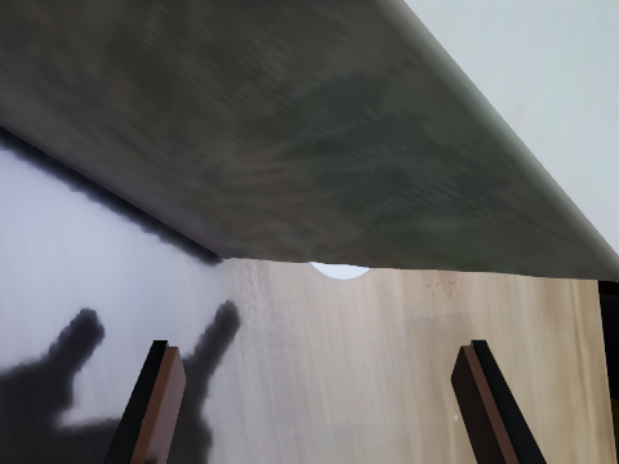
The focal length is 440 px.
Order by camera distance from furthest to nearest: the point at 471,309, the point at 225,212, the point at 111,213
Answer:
the point at 471,309, the point at 111,213, the point at 225,212

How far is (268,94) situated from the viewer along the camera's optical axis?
0.08 m

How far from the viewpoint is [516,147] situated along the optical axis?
0.06 meters

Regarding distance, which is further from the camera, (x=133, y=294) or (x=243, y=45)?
(x=133, y=294)

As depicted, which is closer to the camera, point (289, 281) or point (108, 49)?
point (108, 49)

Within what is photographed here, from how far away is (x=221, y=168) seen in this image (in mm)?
118

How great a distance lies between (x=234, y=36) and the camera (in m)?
0.07

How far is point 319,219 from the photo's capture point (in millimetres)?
121

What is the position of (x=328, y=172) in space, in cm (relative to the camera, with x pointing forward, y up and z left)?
(9.3, 1.3, -0.4)

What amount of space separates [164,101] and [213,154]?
0.02 m

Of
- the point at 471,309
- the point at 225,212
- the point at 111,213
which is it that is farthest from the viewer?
the point at 471,309

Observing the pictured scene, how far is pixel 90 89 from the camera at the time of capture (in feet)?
0.35

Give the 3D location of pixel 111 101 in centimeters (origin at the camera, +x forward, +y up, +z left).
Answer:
(10.9, 3.2, 4.9)

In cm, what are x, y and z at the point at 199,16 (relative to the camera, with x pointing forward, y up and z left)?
(6.5, 3.2, 1.6)

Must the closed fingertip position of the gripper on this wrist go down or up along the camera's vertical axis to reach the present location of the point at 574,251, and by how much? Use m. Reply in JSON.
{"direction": "up", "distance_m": 0.032}

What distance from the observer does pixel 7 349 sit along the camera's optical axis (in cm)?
18.5

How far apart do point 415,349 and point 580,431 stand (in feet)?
0.85

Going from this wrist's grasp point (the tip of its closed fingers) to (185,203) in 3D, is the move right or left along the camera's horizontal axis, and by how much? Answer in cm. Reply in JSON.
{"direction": "left", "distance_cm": 5.0}

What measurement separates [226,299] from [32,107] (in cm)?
13.4

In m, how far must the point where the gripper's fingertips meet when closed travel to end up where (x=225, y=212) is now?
0.06

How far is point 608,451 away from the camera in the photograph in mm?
477

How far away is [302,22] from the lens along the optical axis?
58 millimetres

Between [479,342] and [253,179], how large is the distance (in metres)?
0.07

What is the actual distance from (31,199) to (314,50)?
0.588ft

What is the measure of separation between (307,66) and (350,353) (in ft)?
0.81

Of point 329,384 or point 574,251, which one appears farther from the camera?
point 329,384

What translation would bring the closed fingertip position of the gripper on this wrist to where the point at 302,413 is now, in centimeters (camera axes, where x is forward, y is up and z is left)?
(14.4, -7.3, 0.7)
